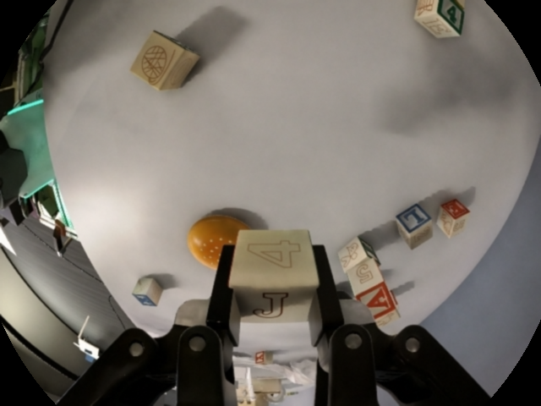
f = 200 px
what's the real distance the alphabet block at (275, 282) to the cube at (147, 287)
approximately 25.0 centimeters
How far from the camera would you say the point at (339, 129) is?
approximately 14.4 centimeters
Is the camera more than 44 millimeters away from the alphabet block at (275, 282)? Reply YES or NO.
YES
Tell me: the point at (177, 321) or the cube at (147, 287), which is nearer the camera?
the point at (177, 321)
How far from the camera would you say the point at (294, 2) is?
approximately 9.1 centimeters
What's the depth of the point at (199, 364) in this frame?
approximately 3.7 centimeters
